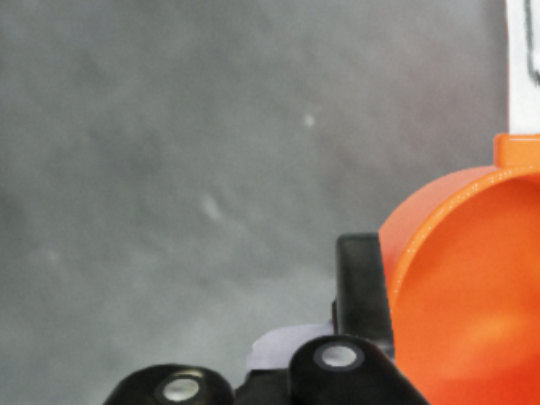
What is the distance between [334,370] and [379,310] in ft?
0.066

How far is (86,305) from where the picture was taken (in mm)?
243

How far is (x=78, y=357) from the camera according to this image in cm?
24.8

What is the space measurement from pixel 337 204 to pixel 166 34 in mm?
55

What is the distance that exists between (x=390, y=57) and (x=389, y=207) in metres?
0.035

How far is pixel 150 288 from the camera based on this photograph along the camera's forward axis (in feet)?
0.789

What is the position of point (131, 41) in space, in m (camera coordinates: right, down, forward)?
(-0.030, -0.035, 0.219)

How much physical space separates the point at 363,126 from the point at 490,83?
0.097 feet

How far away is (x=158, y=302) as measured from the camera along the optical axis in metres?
0.242

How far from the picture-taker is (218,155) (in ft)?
0.746

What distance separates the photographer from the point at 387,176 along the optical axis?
22.7cm

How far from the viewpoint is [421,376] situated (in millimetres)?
182

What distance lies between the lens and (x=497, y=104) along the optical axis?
220 mm

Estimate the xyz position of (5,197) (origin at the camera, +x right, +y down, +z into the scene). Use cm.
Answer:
(-6.1, -0.1, 23.4)

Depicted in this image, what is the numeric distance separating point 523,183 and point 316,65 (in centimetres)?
5.8

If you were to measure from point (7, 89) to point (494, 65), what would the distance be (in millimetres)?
108

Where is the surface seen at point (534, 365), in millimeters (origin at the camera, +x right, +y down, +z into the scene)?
(49, 30, 183)

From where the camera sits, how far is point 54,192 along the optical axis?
23.3cm
